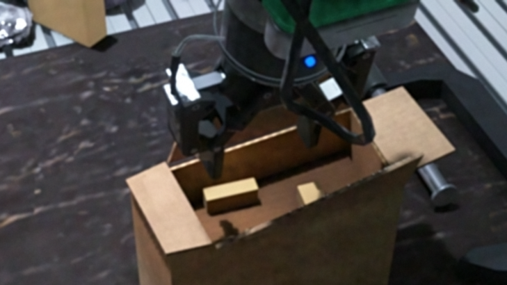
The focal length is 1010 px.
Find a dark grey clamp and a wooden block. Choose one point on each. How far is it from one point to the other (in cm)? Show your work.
Dark grey clamp: pixel (494, 263), depth ≈ 82.6 cm
Wooden block: pixel (224, 199), depth ≈ 77.2 cm
Offset in the image plane ≈ 22.4 cm
Depth offset = 82.6 - 77.2 = 5.4 cm
Distance = √(offset in the image plane² + depth offset²) = √(22.4² + 5.4²) = 23.0 cm
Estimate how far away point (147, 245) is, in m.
0.752
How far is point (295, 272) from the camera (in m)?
0.764
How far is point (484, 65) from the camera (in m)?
1.041
